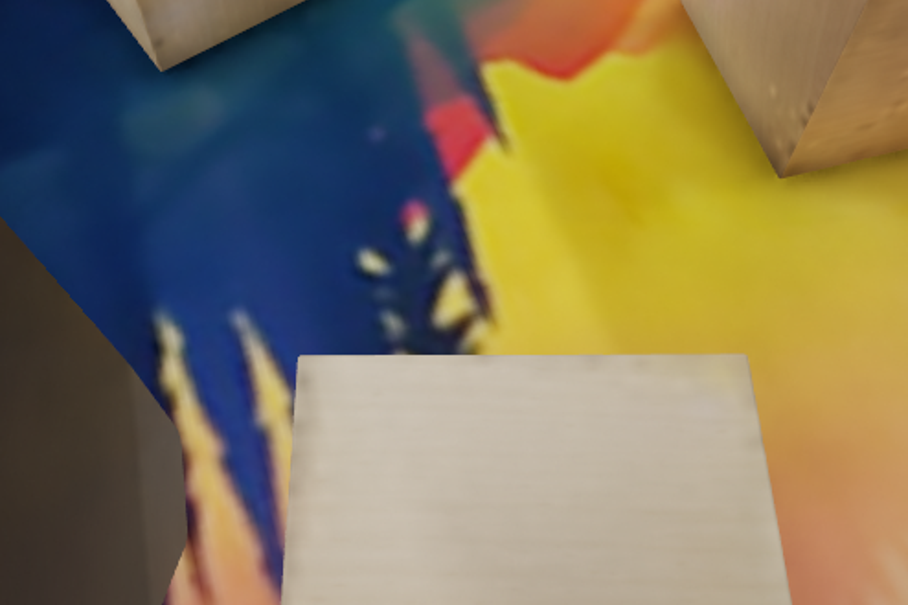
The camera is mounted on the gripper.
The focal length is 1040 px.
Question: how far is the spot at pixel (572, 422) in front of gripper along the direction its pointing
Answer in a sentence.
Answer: To be level with the spot at pixel (572, 422), the gripper must still advance 3.3 centimeters.

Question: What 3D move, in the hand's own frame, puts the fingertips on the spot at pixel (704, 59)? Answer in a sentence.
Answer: In the end effector's own frame, reaching the spot at pixel (704, 59) takes a move of 5.2 centimeters to the right, 2.5 centimeters up and 15.7 centimeters forward.

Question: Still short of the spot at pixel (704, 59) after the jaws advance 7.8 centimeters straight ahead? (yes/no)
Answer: yes

